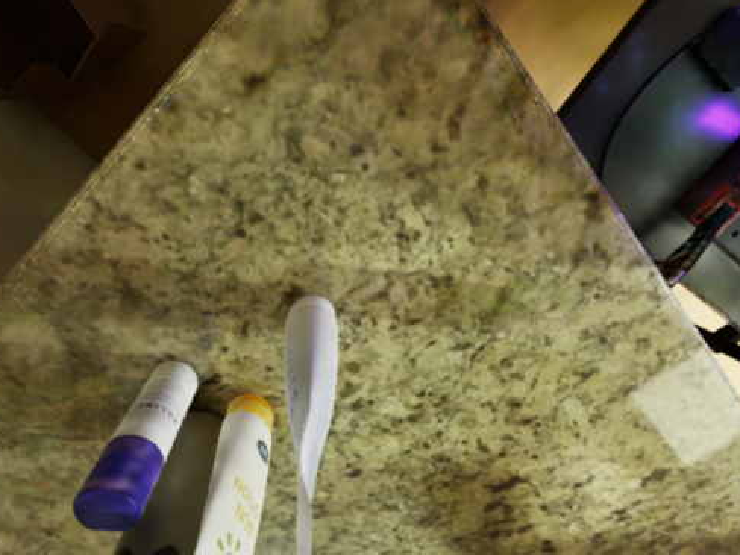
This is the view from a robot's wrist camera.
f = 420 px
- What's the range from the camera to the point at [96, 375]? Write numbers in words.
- two hundred ninety-four millimetres
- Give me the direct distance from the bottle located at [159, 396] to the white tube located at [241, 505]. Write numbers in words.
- eighty-eight millimetres
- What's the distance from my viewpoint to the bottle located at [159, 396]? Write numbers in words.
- two hundred fifty-six millimetres
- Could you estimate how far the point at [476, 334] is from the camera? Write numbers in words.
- three hundred twenty-seven millimetres
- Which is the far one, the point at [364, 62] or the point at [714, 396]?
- the point at [714, 396]
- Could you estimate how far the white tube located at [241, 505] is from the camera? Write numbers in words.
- two hundred twenty-eight millimetres
